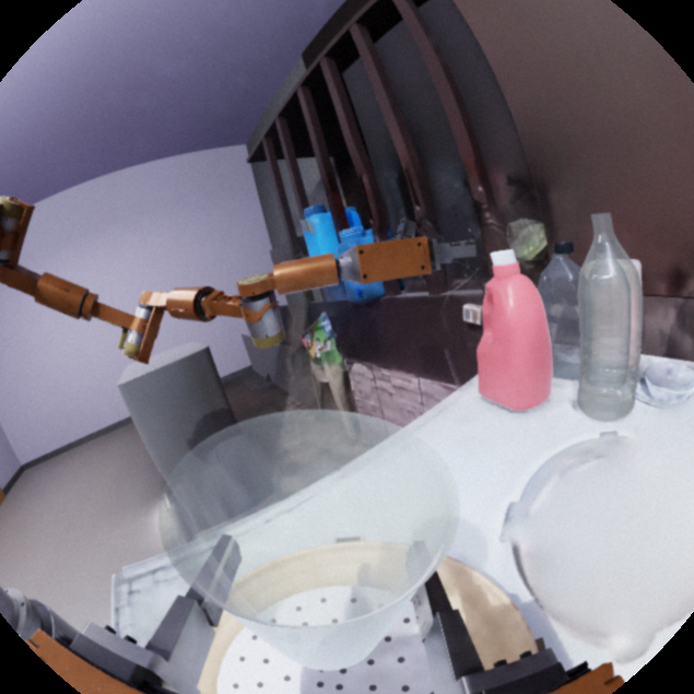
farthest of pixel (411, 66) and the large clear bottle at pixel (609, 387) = Pixel (411, 66).
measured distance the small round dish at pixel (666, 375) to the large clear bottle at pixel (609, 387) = 212 mm.
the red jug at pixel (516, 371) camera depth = 398 mm.
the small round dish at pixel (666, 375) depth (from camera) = 319 mm.
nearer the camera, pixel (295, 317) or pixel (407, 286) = Pixel (407, 286).
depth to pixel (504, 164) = 612 mm.
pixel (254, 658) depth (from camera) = 127 mm.
